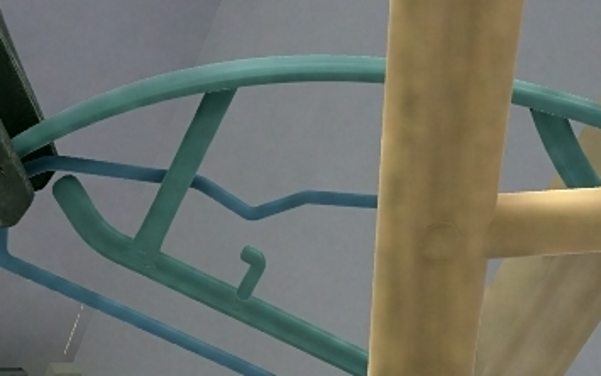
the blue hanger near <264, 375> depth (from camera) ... 30 cm.
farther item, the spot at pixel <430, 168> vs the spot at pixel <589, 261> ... The spot at pixel <589, 261>.
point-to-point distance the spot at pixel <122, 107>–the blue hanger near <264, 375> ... 10 cm.
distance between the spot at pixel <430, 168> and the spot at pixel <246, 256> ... 22 cm.
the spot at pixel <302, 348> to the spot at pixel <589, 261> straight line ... 10 cm.
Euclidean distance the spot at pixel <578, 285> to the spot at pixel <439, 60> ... 27 cm.
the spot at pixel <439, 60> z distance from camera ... 6 cm.
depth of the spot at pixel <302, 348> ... 29 cm.
